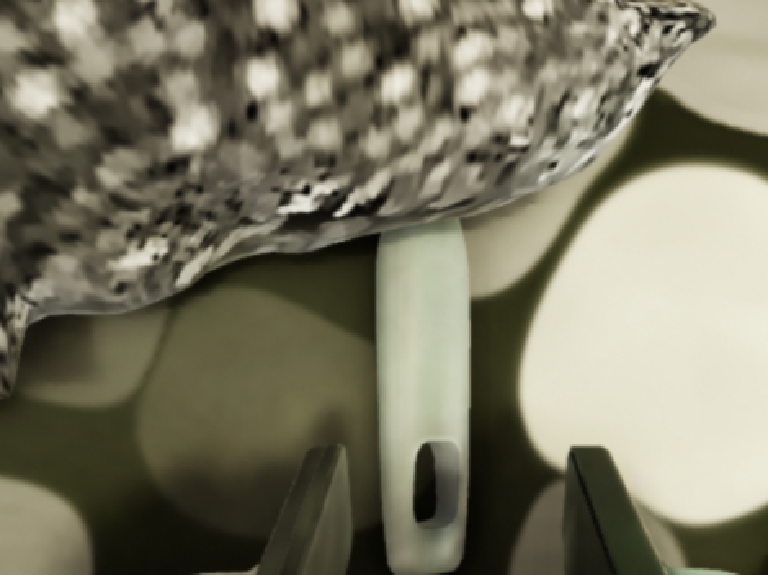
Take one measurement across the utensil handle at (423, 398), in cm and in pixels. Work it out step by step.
Real span ≈ 2.2 cm
Endpoints: (379, 398), (468, 398)
Span in the image = 468 − 379 = 89 px
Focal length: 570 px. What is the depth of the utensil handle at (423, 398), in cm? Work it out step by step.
Distance from the camera = focal length × real span / span in the image = 570 × 2.2 / 89 = 14.1 cm
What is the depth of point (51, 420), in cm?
13.2
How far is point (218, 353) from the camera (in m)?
0.14
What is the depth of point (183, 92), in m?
0.08
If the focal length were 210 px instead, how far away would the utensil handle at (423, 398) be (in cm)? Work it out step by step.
Distance from the camera = focal length × real span / span in the image = 210 × 2.2 / 89 = 5.2 cm
